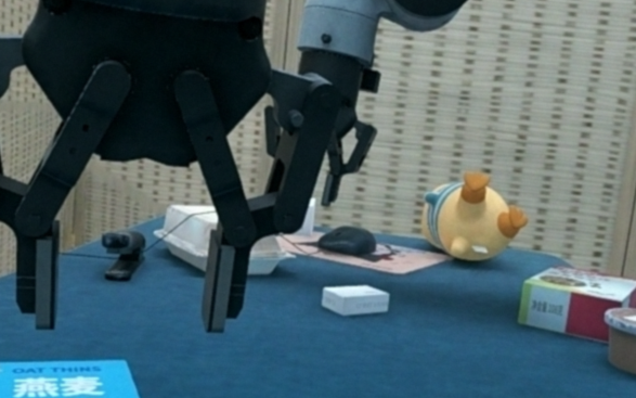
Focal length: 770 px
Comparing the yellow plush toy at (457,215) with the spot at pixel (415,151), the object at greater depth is the spot at pixel (415,151).
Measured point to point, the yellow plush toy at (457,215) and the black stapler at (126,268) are 51 centimetres apart.
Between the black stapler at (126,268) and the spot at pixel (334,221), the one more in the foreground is the black stapler at (126,268).
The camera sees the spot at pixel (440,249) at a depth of 128 centimetres.
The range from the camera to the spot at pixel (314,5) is 88 centimetres.
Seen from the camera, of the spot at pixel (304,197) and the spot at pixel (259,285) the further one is the spot at pixel (259,285).
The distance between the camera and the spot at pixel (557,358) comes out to 71 centimetres.
